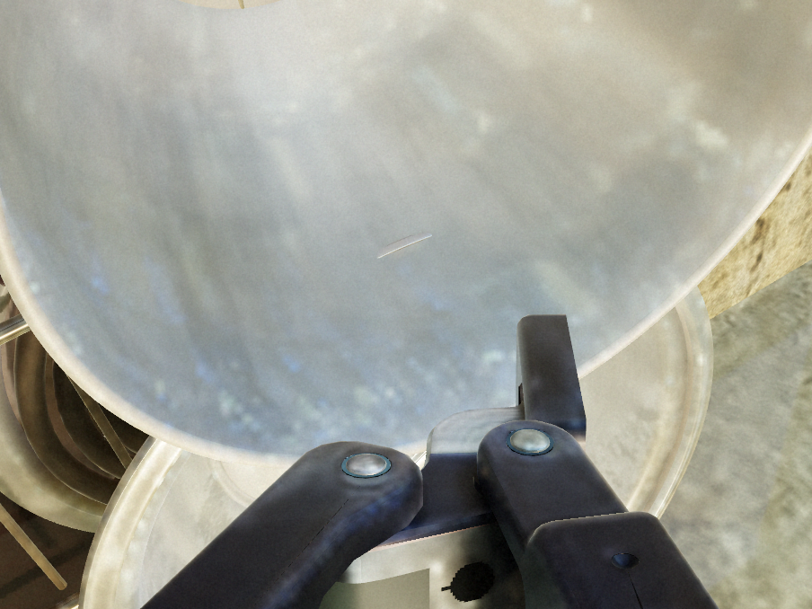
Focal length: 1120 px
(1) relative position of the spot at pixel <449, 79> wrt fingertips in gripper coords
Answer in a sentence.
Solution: To touch the spot at pixel <449, 79>, the robot must shift its gripper 1.7 inches left, 0.4 inches up and 6.5 inches forward.
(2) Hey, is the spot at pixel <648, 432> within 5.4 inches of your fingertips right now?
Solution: no
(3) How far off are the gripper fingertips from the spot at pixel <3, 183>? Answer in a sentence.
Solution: The distance from the fingertips to the spot at pixel <3, 183> is 5.1 inches.
